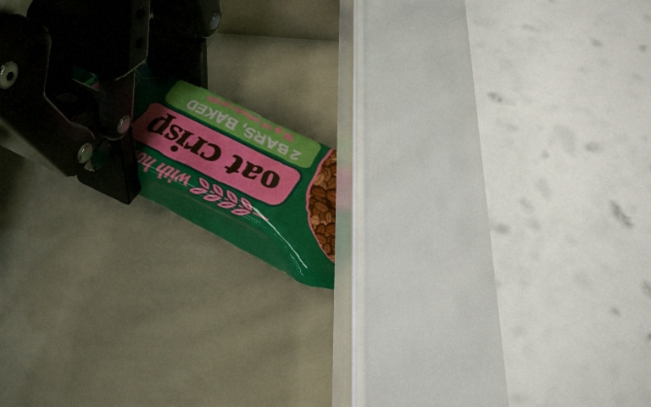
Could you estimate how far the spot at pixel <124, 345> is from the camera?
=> It's roughly 28.2 centimeters from the lens.
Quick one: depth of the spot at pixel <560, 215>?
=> Looks like 12.3 centimeters.
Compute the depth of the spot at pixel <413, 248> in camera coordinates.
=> The spot at pixel <413, 248> sits about 11.8 centimeters away.
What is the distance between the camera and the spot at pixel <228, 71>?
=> About 35.8 centimeters.
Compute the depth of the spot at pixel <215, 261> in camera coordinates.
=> Estimated at 30.3 centimeters.
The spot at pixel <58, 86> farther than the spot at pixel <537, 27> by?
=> It's 9.1 centimeters deeper.
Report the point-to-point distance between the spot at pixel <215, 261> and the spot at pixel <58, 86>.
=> Roughly 9.3 centimeters.
